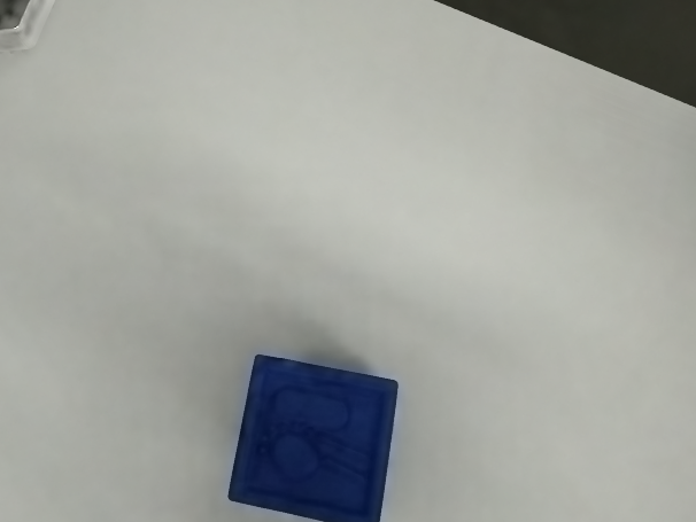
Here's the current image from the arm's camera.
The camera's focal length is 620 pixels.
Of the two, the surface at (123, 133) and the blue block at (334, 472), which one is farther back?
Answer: the surface at (123, 133)
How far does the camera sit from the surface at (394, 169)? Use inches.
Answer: 14.4 in
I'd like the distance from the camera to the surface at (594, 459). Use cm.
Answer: 32.9 cm
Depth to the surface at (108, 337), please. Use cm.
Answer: 34.0 cm
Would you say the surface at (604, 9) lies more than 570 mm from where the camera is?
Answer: yes
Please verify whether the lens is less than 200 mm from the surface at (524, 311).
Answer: no
